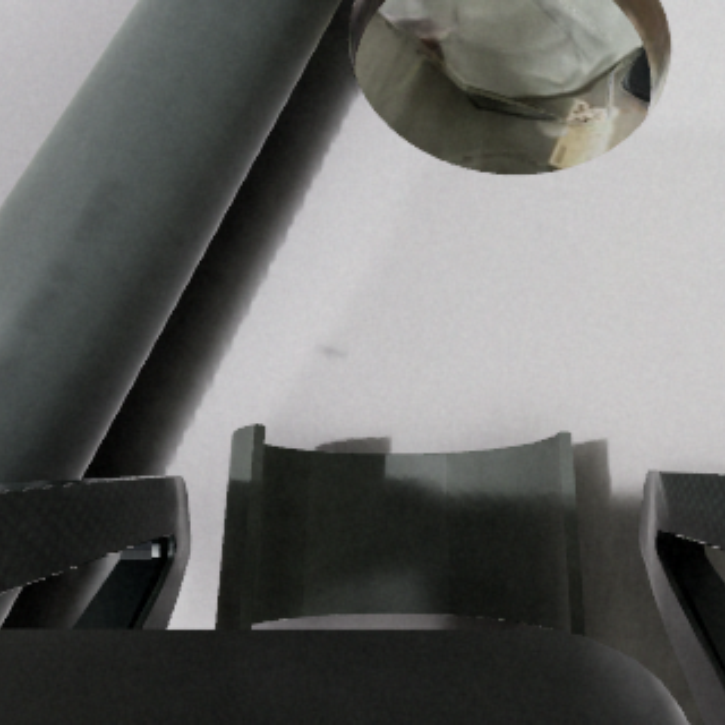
Side of the grey curved pipe segment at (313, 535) with respect to the end effector: left or right? Format: JSON
Answer:
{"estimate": "left"}
Side of the point at (558, 263) with respect to the end effector: left or right? Format: JSON
Answer:
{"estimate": "right"}
For pointing straight at the point at (558, 263), is the needed shift up or down in the camera frame? Format: JSON
Answer:
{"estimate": "up"}
In this picture, how far from the camera is the point at (558, 263) in centimetres? Format: JSON
Answer:
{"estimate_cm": 13.3}
